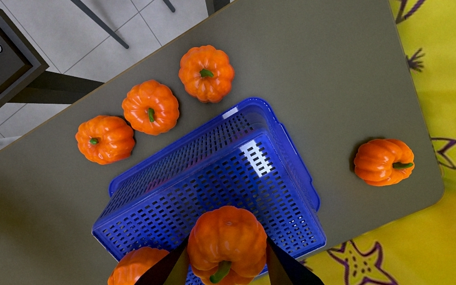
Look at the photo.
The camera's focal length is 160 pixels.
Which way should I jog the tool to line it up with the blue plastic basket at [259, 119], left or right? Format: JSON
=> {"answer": "right"}
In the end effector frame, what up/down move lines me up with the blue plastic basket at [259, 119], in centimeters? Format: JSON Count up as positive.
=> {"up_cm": 14.9}
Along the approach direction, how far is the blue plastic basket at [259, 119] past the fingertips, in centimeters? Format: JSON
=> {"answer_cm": 2.7}
